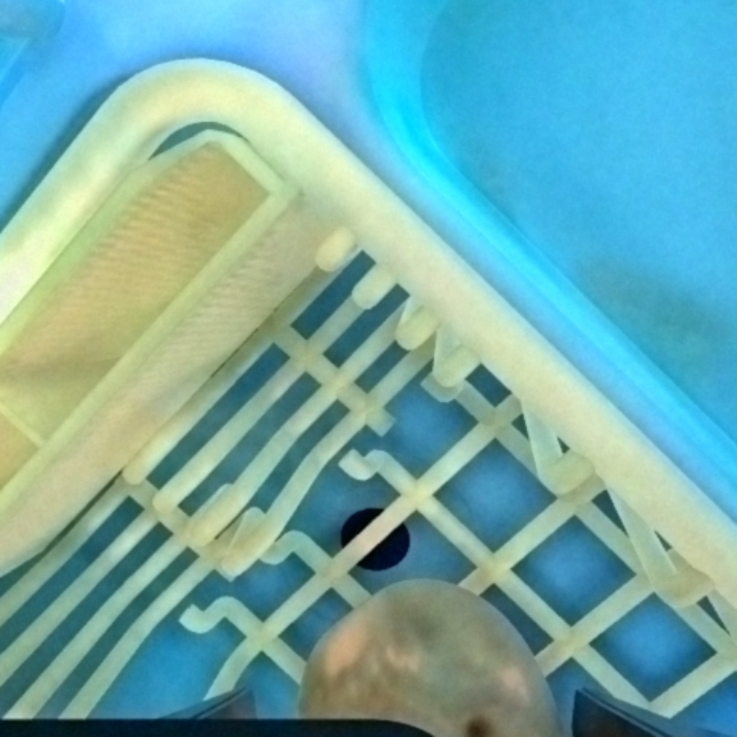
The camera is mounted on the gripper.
Input: How far into the scene is pixel (229, 309), counting from the camera in cm? Roughly is fine. Say it as you would aloud.
Output: Twelve centimetres
Input: Please report the distance between the lens and pixel (38, 523). Measure in cm. Roughly is fine. Say it as you would aloud.
Output: Fourteen centimetres
Input: What's the depth to pixel (559, 108) in cm? Roughly is fine. Say it as you would aloud.
Output: Fifteen centimetres
